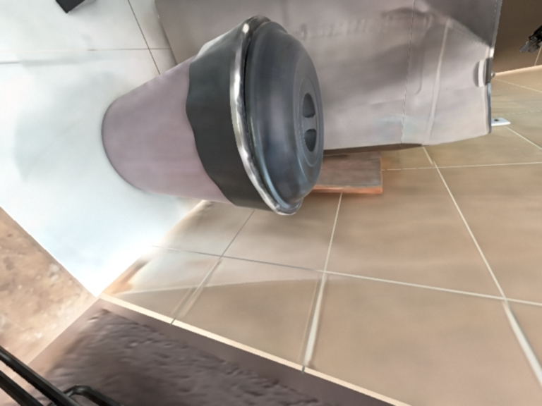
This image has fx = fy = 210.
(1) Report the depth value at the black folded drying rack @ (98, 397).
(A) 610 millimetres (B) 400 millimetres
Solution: (B) 400 millimetres
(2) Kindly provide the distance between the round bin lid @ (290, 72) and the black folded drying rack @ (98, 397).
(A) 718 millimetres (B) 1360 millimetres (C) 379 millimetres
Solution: (A) 718 millimetres
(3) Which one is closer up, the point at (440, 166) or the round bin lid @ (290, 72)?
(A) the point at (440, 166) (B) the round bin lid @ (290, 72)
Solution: (B) the round bin lid @ (290, 72)
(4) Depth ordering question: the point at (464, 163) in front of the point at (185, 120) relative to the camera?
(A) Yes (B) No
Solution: (B) No
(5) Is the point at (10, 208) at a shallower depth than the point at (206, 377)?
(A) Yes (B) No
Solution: (B) No
